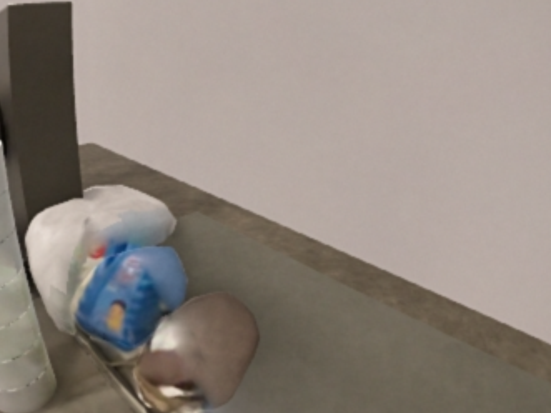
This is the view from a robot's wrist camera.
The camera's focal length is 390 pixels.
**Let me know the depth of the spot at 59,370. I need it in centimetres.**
Somewhere near 46.8 cm.

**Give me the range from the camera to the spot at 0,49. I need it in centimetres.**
Looks like 54.3 cm.

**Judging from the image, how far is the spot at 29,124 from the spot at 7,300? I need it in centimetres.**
The distance is about 36.4 cm.

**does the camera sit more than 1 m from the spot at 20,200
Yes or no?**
no

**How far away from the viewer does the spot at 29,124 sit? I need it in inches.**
The camera is 22.6 in from the spot at 29,124.

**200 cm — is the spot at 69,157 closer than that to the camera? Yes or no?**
yes

